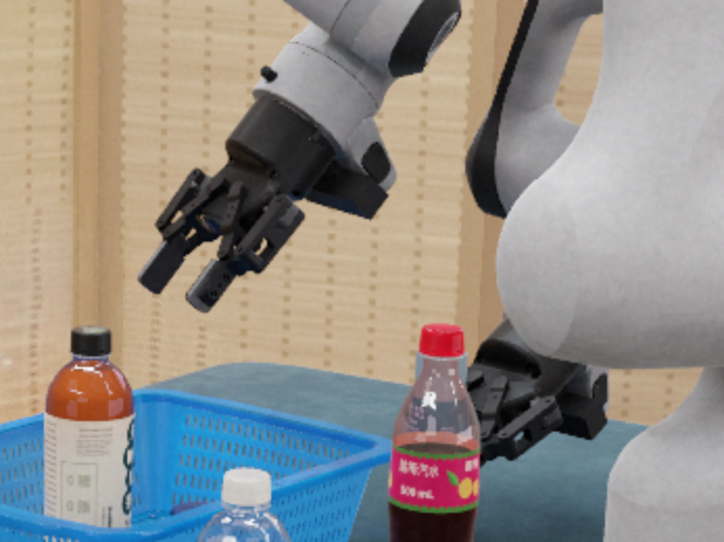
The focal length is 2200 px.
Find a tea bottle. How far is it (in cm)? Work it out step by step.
Position in the image: (105, 436)
Endpoints: (44, 437), (133, 440)
Size in the image = √((133 - 44)² + (440 - 437)²) = 89 px
Actual size ≈ 6.6 cm
Distance from the camera = focal length · actual size / size in the image = 2200 · 6.6 / 89 = 163.1 cm
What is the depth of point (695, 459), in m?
1.173
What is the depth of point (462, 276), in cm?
274.8
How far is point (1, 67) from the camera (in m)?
2.687
